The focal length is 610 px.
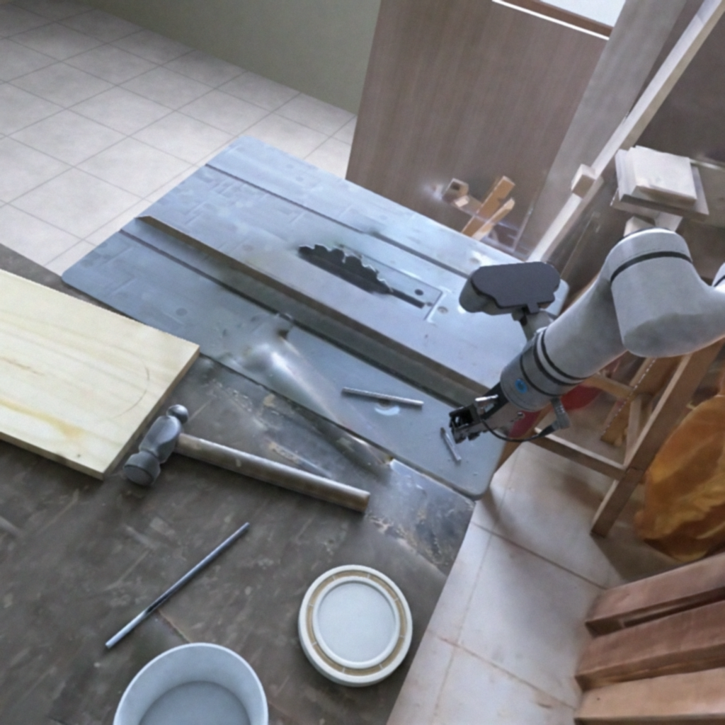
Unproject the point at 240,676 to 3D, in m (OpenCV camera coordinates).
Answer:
(-0.100, 0.258, 0.497)

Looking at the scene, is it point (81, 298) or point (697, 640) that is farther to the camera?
point (697, 640)

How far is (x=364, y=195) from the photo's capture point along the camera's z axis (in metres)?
1.117

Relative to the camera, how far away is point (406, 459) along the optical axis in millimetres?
742

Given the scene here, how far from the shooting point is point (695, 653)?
48.60 inches

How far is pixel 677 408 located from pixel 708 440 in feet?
0.718

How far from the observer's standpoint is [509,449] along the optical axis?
170.4 cm

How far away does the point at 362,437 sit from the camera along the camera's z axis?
0.753 m

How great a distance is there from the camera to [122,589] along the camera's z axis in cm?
57.9

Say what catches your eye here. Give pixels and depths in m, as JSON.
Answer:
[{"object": "thin metal rod", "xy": [151, 609], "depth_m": 0.568}, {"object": "pale wooden board", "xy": [100, 384], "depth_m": 0.710}, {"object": "hammer", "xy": [168, 432], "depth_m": 0.666}]

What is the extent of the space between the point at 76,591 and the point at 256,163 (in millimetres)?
802

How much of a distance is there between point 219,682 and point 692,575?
4.045ft

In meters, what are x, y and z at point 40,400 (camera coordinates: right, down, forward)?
(-0.361, 0.043, 0.680)

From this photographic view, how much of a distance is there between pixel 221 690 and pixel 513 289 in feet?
1.471

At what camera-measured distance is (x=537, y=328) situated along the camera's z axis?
563mm

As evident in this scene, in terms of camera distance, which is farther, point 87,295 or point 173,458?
point 87,295

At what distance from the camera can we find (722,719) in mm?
1098

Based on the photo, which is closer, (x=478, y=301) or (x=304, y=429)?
(x=478, y=301)
